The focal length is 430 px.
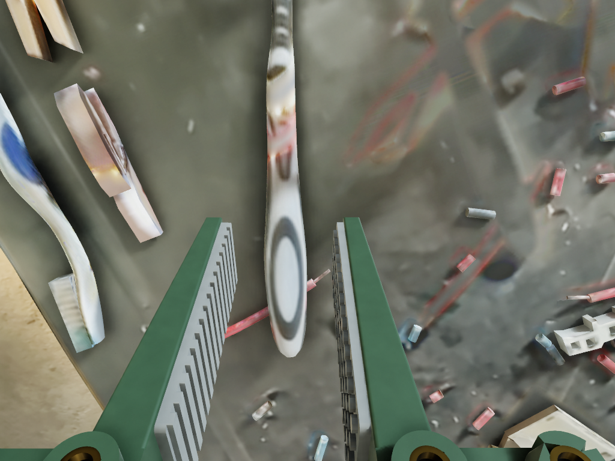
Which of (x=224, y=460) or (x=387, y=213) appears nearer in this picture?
(x=387, y=213)

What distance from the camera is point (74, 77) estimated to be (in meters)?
0.163

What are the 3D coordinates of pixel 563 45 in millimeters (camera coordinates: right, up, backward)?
(94, 68, -160)

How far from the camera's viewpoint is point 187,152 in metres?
0.169

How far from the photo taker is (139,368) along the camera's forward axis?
8.1 cm

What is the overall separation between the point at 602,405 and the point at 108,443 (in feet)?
0.684

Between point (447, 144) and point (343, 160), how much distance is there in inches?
1.60

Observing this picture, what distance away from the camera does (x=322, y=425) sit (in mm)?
193

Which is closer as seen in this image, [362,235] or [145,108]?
[362,235]

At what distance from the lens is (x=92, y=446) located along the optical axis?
0.063 metres

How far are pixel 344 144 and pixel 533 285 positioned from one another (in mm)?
98

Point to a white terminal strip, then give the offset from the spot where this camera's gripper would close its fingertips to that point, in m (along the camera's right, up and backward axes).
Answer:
(572,338), offset (0.115, -0.037, -0.044)

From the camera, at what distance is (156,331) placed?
0.292 ft

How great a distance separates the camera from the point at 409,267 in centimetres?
17.8

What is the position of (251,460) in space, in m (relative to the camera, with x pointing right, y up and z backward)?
(-0.026, -0.105, -0.197)

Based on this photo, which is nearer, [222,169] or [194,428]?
[194,428]

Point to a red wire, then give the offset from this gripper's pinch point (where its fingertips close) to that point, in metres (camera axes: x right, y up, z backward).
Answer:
(600, 297), offset (0.127, -0.020, -0.043)

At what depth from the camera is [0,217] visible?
0.573 feet

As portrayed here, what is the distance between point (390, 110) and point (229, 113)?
61 millimetres
